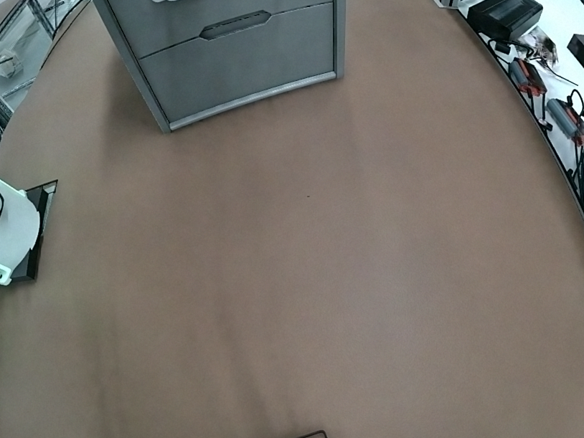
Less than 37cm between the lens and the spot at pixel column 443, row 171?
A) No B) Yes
A)
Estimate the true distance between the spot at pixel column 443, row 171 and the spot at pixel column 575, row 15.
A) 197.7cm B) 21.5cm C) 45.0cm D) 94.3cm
D)
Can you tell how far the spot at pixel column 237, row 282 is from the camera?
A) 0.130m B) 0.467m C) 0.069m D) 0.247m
B)
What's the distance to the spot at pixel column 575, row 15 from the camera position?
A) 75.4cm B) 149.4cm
A)
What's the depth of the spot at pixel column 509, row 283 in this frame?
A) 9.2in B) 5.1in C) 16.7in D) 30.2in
C)
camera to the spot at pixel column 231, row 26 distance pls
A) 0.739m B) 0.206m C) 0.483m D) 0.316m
C)
